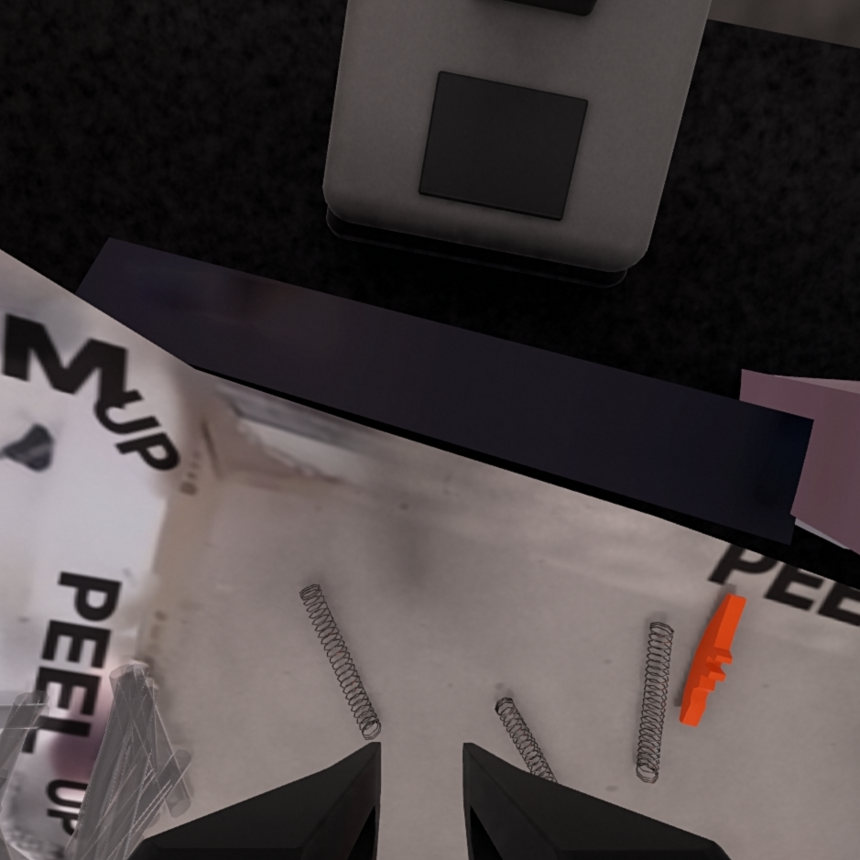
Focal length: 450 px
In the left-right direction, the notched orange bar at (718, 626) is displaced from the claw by 0.098m to the right.
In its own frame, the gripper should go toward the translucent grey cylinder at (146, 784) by 0.091m to the left and 0.028m down.
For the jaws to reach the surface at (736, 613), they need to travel 0.104m to the right, 0.029m up and 0.031m forward.
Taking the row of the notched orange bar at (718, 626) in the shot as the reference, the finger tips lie below it.
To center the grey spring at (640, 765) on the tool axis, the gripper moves 0.080m to the right and 0.030m down.
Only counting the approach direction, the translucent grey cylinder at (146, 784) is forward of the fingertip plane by 0.038m.
